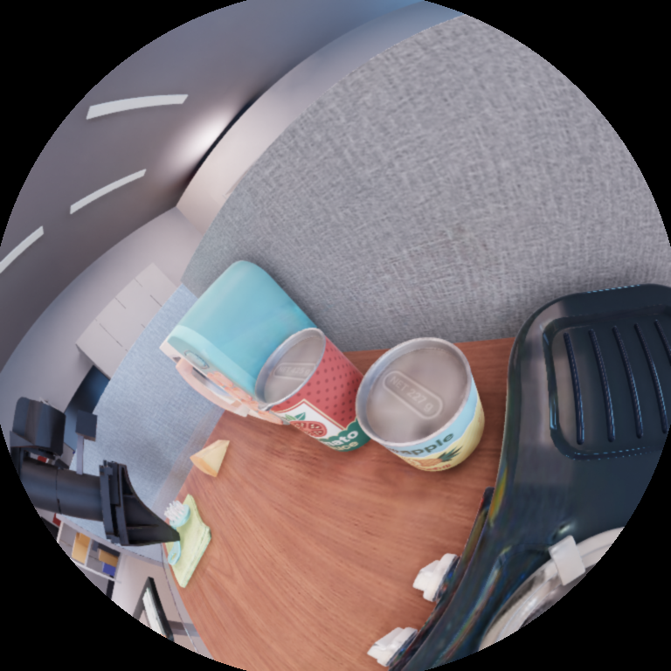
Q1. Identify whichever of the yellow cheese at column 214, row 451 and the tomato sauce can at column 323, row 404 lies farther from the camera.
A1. the yellow cheese

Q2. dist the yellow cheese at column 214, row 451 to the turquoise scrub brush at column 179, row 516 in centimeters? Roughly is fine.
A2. about 11 centimetres

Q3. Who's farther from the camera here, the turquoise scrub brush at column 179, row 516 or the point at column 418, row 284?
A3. the turquoise scrub brush at column 179, row 516

